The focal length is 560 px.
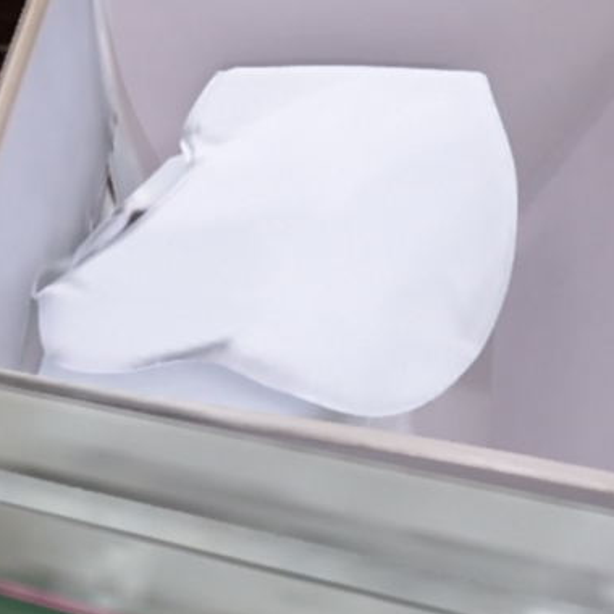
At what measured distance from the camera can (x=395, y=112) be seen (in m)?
0.197

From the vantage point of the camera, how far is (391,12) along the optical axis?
0.698ft

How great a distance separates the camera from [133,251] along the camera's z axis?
177 millimetres

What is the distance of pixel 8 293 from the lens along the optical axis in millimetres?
158

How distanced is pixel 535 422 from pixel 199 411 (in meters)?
0.168

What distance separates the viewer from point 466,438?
0.280 m

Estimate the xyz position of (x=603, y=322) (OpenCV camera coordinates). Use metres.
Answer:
(0.095, 0.006, 0.210)

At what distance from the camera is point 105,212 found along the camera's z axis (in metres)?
0.245

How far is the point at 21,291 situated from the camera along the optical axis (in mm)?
166

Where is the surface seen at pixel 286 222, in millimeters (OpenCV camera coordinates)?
(-9, -26, 180)

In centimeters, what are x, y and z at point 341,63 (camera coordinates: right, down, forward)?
(1.0, -9.7, 23.6)

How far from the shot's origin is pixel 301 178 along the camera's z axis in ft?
0.613

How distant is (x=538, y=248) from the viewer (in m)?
0.269
